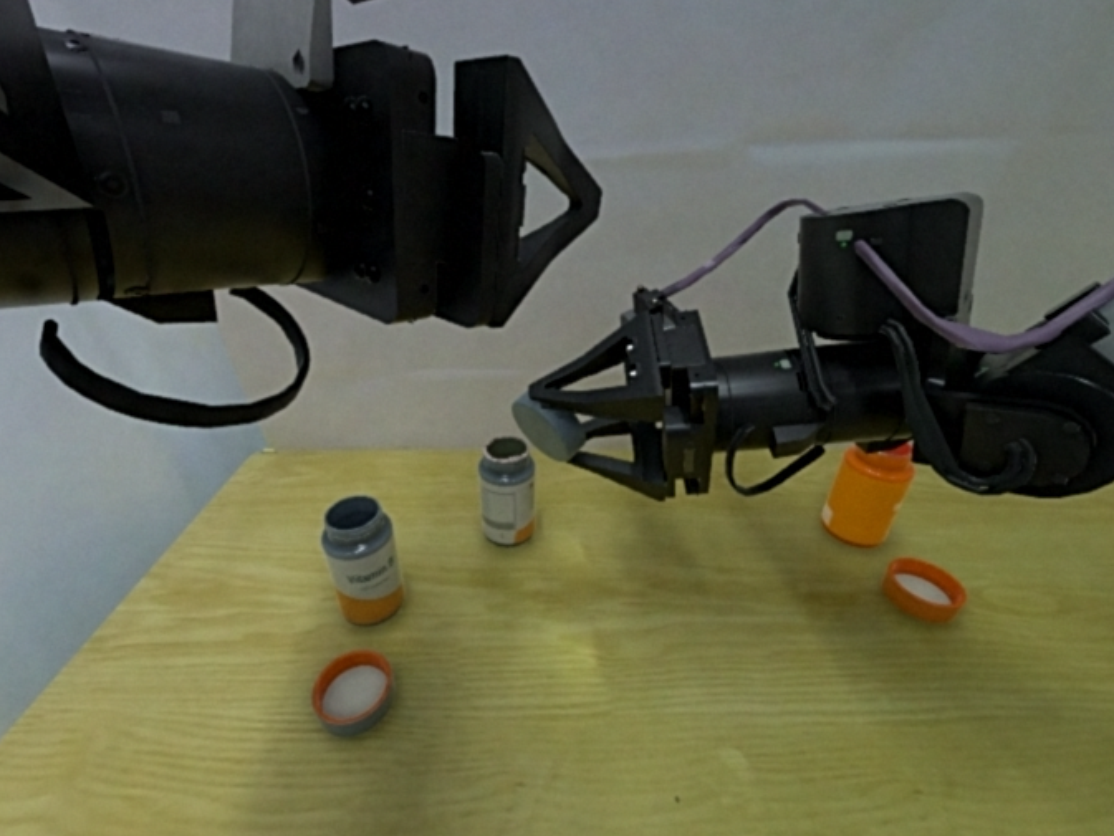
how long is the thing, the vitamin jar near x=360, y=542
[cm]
10.0 cm
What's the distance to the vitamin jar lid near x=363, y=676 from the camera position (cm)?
34.2 cm
